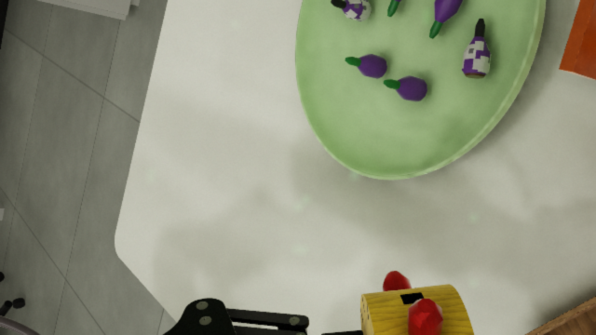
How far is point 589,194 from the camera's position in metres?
0.34

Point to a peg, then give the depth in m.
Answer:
(429, 317), 0.232 m

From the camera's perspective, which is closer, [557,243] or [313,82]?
[557,243]

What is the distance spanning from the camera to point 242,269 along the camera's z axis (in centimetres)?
56.5

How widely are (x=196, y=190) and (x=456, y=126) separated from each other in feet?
1.00

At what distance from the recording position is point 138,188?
0.72 meters

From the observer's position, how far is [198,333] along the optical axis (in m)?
0.28

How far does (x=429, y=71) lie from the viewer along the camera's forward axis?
419 millimetres

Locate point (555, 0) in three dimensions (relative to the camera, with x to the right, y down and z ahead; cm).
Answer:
(14.0, -9.1, 36.0)

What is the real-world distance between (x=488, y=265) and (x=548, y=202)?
5.2 centimetres

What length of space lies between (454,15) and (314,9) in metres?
0.12

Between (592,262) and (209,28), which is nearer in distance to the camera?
(592,262)

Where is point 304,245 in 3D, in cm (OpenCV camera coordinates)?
(0.5, 5.9, 50.5)

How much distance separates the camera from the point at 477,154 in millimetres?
392

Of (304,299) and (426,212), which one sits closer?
(426,212)

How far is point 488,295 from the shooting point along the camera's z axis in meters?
0.38

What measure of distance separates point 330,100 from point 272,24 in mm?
116

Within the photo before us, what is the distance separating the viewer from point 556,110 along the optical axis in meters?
0.35
